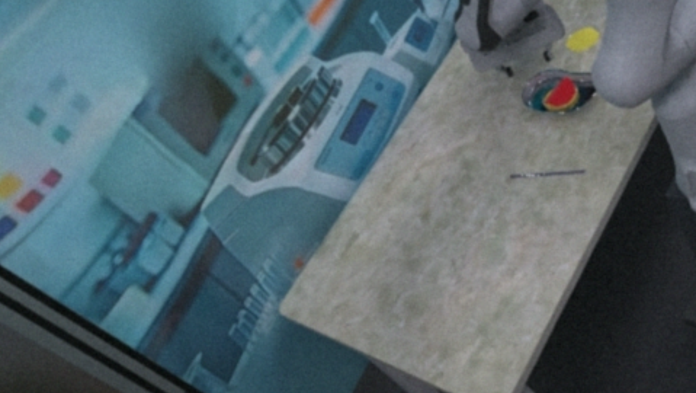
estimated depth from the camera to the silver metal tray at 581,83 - 1.63m
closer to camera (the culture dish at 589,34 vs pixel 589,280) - the culture dish at 589,34
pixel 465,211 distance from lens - 1.60m
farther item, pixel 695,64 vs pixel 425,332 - pixel 425,332
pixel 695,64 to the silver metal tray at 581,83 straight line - 0.53m
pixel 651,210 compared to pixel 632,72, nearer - pixel 632,72
